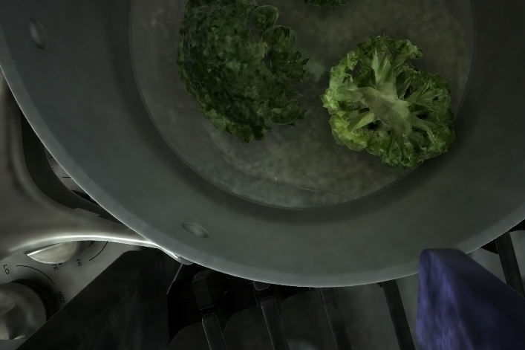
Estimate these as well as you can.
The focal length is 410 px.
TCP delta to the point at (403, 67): Right by 5.6 centimeters / up by 5.8 centimeters / forward by 12.5 centimeters.
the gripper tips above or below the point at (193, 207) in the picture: Below.
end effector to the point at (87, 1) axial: 10.6 centimeters.
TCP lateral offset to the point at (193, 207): Left by 4.0 centimeters.
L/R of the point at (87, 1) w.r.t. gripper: Left.
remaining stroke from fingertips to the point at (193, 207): 8.8 centimeters.
